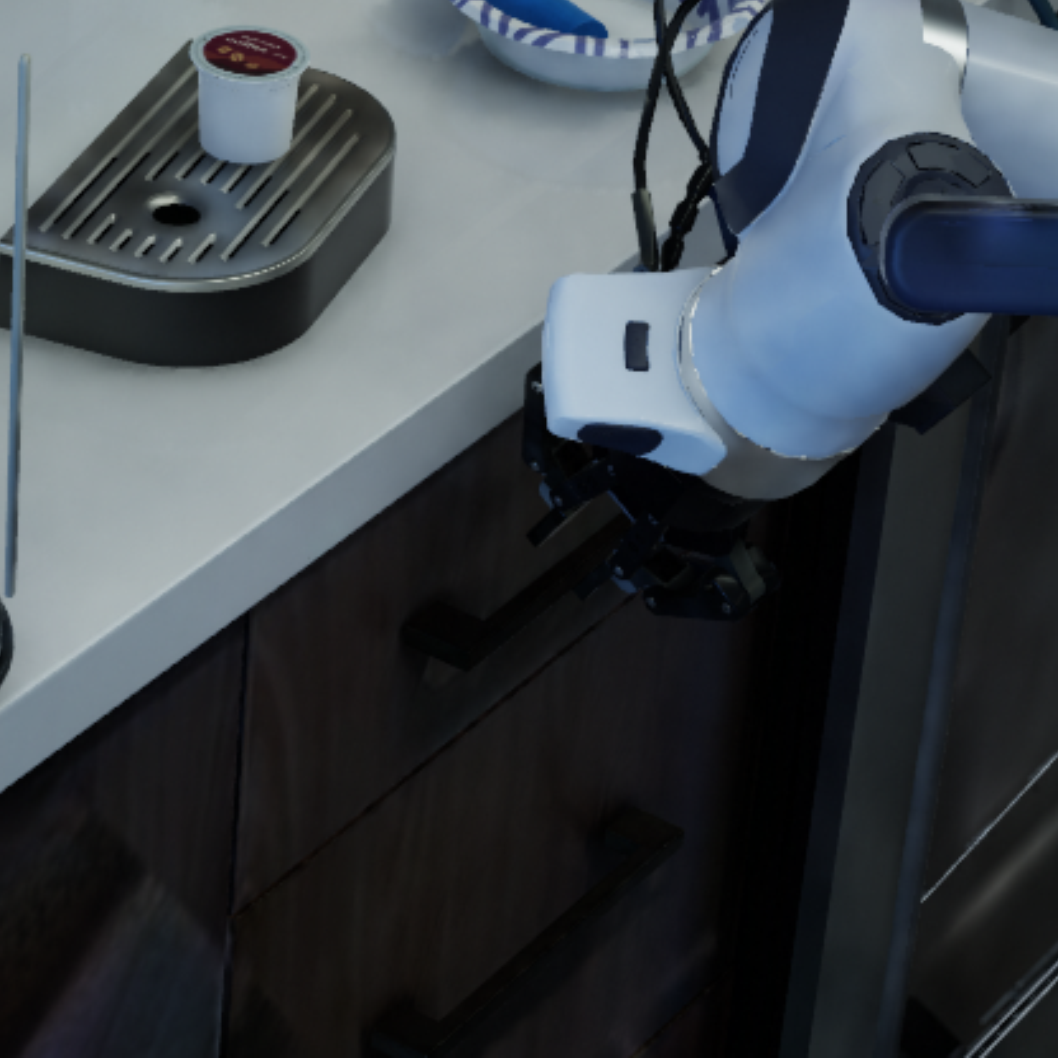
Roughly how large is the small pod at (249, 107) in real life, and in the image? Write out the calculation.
Physical size ≈ 5.9 cm
Edge pixels: (249, 25), (249, 162)
Size in pixels = 162 − 25 = 137 px
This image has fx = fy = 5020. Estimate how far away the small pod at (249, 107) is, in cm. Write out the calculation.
Depth = focal length × physical size ÷ size in pixels = 5020 × 5.9 ÷ 137 = 216.2 cm
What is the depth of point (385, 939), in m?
2.196
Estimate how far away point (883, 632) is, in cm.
242.1
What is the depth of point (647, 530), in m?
2.050
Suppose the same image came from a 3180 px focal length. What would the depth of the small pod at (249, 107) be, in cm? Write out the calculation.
Depth = focal length × physical size ÷ size in pixels = 3180 × 5.9 ÷ 137 = 136.9 cm
